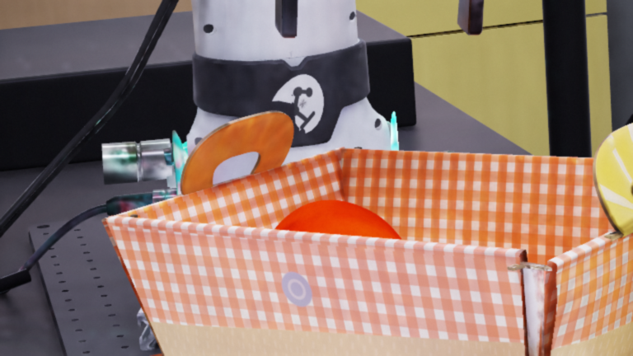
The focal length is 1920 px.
**Question:** Checking: how far is point [58, 256] from point [228, 54] (m)? Round it.
**Answer:** 0.3 metres

**Question:** Point [10, 189] or point [70, 311]: which one is farther away from the camera?
**Answer:** point [10, 189]

**Question:** Next, the distance between point [253, 248] and point [309, 55]. Give it in m. Round it.
**Answer:** 0.4 metres

**Question:** In this picture, how far from the camera is point [145, 40] (m)? Round it.
**Answer:** 1.2 metres

